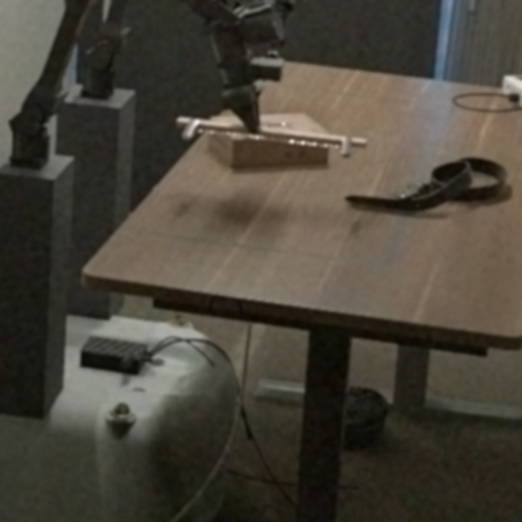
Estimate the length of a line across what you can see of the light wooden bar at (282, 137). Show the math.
Real size ≈ 35.6 cm
Opposite edges: (176, 125), (366, 147)
Size in pixels = √((366 − 176)² + (147 − 125)²) = 191 px
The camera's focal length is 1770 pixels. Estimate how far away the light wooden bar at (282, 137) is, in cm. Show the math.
Distance from the camera = focal length × real size / size in pixels = 1770 × 35.6 / 191 = 329.9 cm
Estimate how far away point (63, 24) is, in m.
3.31
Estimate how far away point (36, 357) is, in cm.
342.1
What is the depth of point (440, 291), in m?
2.93
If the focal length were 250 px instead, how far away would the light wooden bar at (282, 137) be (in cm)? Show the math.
Distance from the camera = focal length × real size / size in pixels = 250 × 35.6 / 191 = 46.6 cm
